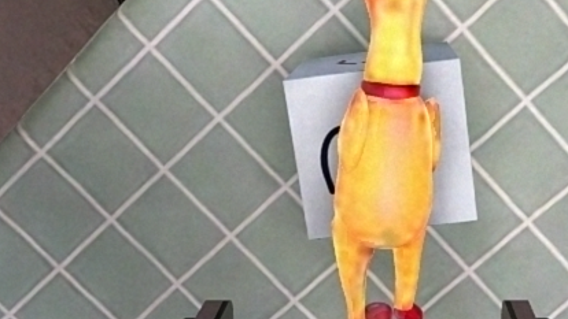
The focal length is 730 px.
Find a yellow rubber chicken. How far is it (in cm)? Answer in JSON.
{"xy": [388, 154], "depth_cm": 25.0}
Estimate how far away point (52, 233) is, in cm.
36.9
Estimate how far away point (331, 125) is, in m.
0.284
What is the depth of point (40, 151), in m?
0.360
